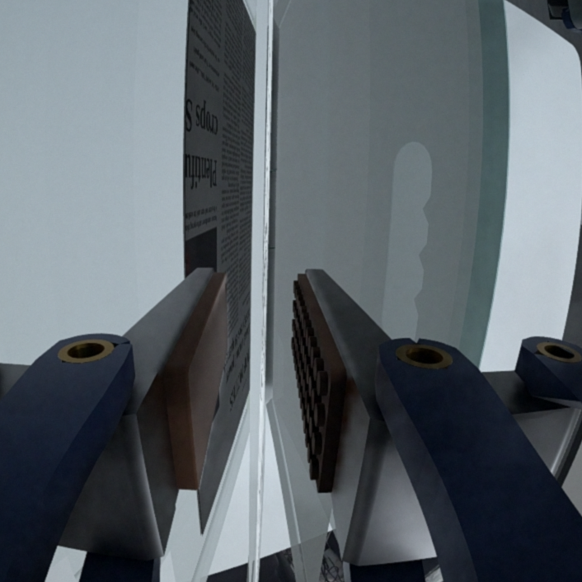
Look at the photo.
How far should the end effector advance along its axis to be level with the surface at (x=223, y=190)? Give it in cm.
The axial distance from the jaws to the surface at (x=223, y=190) is 10.1 centimeters.
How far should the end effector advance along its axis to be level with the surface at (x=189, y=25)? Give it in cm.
The axial distance from the jaws to the surface at (x=189, y=25) is 4.2 centimeters.
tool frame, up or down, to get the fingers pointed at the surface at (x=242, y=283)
To aim directly at the surface at (x=242, y=283), the end effector must shift, in its own frame, down.
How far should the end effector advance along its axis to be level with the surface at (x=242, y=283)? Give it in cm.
The axial distance from the jaws to the surface at (x=242, y=283) is 15.9 centimeters.
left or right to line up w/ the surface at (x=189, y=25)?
The side of the gripper that the surface at (x=189, y=25) is on is the left.
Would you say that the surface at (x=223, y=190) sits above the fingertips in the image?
Yes.
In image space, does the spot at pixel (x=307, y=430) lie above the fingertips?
No.
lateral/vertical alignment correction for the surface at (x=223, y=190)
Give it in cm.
The end effector points straight at the surface at (x=223, y=190) after shifting 1.8 centimeters left and 2.8 centimeters up.
